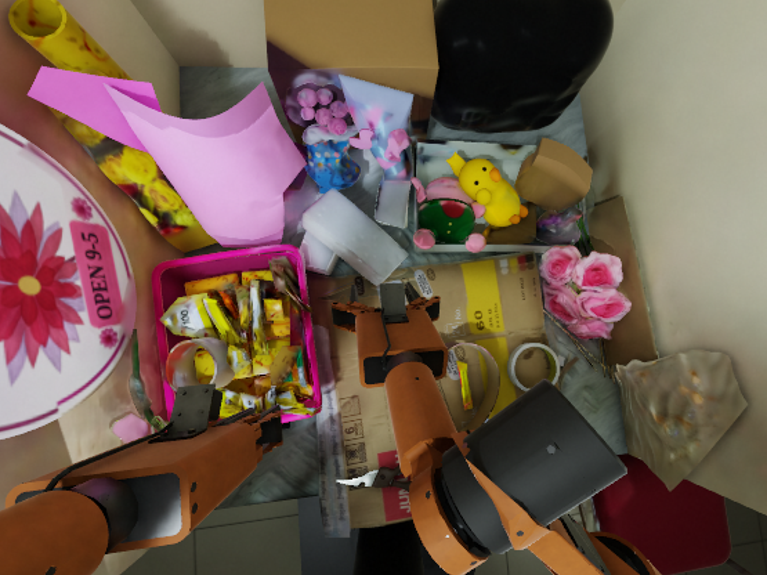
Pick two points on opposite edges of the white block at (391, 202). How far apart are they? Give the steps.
Real size: about 7.9 cm
Edge pixels: (390, 225), (393, 181)
Apparent size = sqrt((393 - 390)^2 + (225 - 181)^2) = 44 px
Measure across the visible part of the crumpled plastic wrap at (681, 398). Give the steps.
Real size: about 17.4 cm
Edge pixels: (674, 352), (694, 468)
Apparent size = sqrt((694 - 674)^2 + (468 - 352)^2) = 118 px
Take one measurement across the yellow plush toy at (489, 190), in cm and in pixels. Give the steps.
Real size: about 13.7 cm
Edge pixels: (467, 161), (514, 223)
Apparent size = sqrt((514 - 467)^2 + (223 - 161)^2) = 78 px
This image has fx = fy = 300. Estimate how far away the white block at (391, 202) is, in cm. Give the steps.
Depth = focal length * real size / apparent size = 300 * 7.9 / 44 = 53.9 cm
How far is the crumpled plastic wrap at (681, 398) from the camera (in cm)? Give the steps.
Depth = focal length * real size / apparent size = 300 * 17.4 / 118 = 44.2 cm
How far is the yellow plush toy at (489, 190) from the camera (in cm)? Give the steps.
Depth = focal length * real size / apparent size = 300 * 13.7 / 78 = 52.7 cm
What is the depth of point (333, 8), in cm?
43.0
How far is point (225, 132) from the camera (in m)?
0.308
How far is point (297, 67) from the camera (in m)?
0.415
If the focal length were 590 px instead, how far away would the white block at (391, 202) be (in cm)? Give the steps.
Depth = focal length * real size / apparent size = 590 * 7.9 / 44 = 105.9 cm
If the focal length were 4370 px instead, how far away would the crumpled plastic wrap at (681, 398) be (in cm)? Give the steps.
Depth = focal length * real size / apparent size = 4370 * 17.4 / 118 = 644.4 cm
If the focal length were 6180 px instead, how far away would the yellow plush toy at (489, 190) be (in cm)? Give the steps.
Depth = focal length * real size / apparent size = 6180 * 13.7 / 78 = 1085.5 cm
